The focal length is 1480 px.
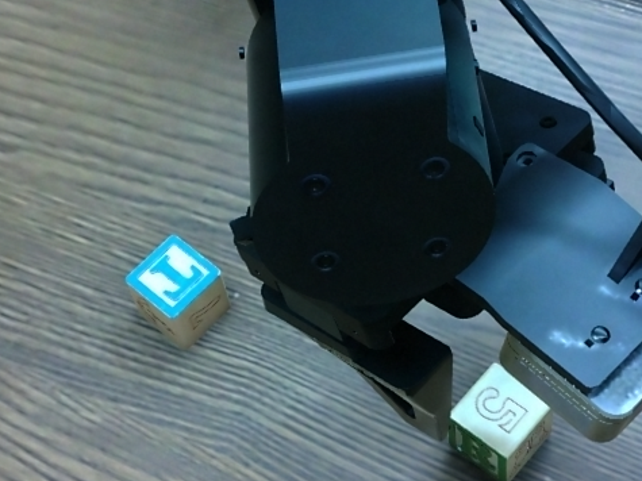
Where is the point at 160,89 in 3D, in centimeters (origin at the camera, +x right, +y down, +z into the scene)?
(-7.8, -7.3, 71.6)

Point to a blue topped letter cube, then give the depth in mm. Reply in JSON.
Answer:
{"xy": [196, 300], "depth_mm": 620}

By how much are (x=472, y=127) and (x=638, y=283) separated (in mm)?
103

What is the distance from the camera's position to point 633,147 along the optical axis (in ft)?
1.321

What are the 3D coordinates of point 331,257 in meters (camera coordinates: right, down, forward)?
(0.003, 0.004, 0.345)

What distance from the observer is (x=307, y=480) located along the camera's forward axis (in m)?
0.603

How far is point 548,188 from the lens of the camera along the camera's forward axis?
432mm

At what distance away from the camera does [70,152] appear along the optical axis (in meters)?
0.702

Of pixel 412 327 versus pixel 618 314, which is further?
pixel 412 327

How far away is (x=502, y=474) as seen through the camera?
0.584m

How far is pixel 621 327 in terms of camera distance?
40.7 cm

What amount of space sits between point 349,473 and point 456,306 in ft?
0.570

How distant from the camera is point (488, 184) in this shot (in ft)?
1.087

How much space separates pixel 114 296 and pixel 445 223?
1.120 ft

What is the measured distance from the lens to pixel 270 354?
635mm

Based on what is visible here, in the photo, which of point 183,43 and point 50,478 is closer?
point 50,478

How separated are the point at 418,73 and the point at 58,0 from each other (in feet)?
1.557
